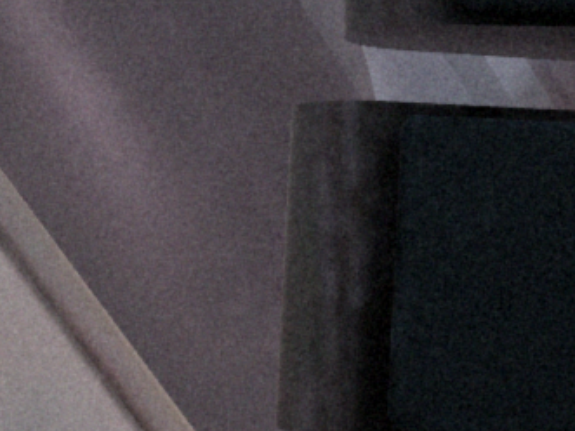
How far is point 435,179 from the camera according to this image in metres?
0.110

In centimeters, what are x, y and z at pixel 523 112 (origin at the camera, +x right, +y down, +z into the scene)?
(1.7, -0.7, 11.2)

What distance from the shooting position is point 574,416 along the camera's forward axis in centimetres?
10.9

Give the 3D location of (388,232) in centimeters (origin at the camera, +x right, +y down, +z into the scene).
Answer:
(0.7, 0.1, 11.2)

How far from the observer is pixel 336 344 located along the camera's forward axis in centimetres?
11.2

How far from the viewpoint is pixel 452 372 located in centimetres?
10.9

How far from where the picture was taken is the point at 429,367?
0.109 meters

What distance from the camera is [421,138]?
0.110 metres

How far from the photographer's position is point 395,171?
112 mm

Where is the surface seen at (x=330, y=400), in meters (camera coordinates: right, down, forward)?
(0.003, 0.013, 0.112)

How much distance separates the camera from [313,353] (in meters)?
0.113

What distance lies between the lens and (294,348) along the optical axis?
0.377ft
